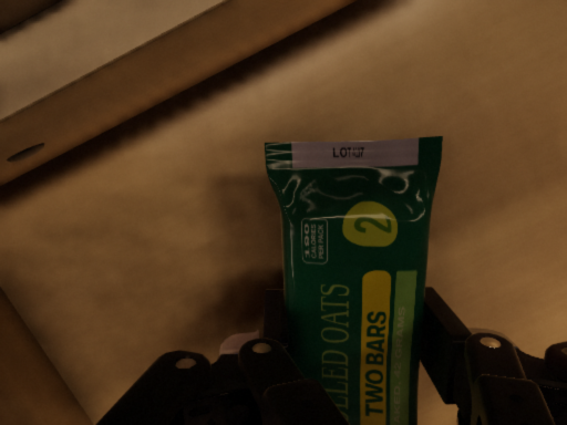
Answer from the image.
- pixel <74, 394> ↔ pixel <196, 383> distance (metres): 0.114
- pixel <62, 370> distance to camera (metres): 0.192
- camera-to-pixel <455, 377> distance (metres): 0.132
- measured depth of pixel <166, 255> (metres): 0.182
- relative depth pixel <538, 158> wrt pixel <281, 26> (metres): 0.042
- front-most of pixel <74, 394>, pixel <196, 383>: pixel <196, 383>
